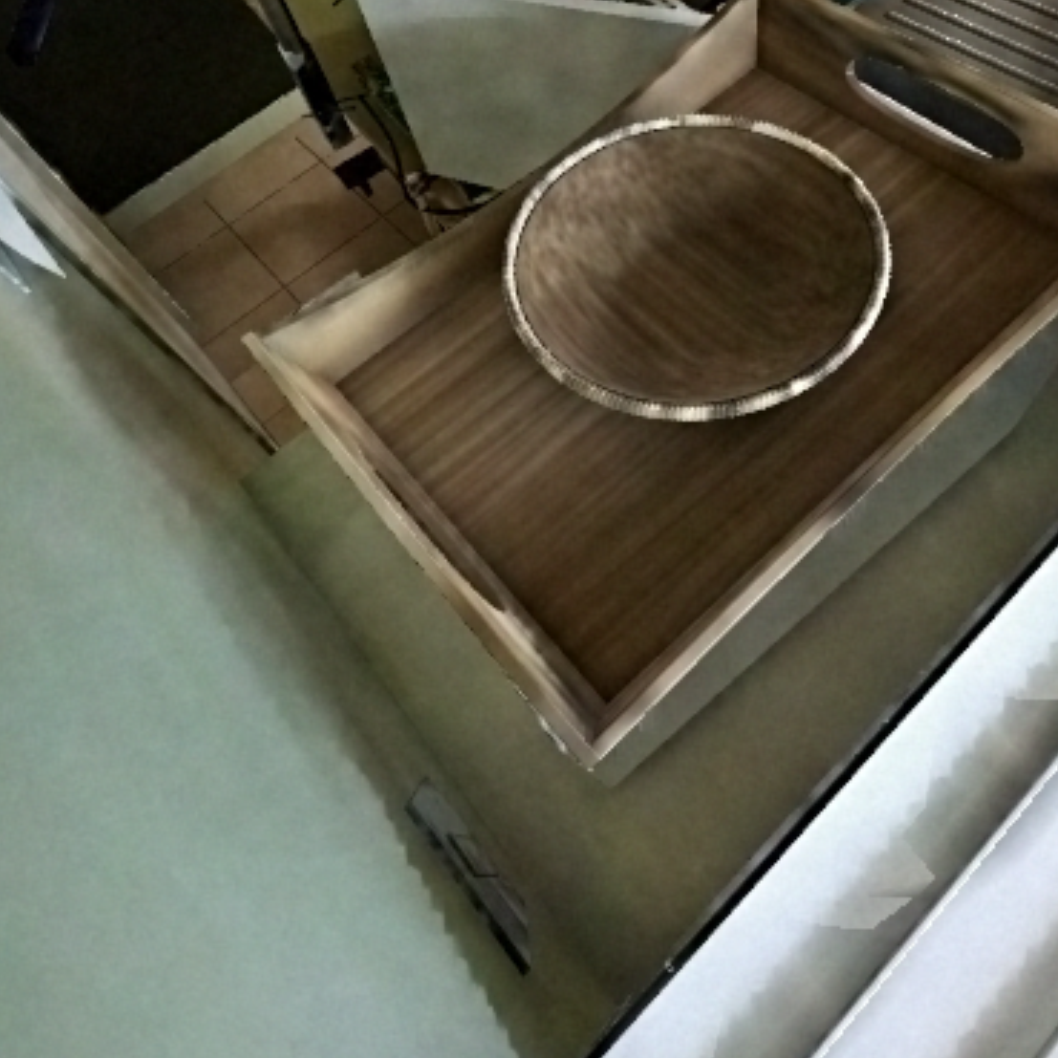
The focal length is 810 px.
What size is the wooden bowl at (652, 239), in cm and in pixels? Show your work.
Real size: about 24.7 cm
Edges: (502, 268), (888, 268)
Apparent size = 888 - 502 = 386 px
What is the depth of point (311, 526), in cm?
89.2
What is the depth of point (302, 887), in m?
0.309
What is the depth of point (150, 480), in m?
0.572
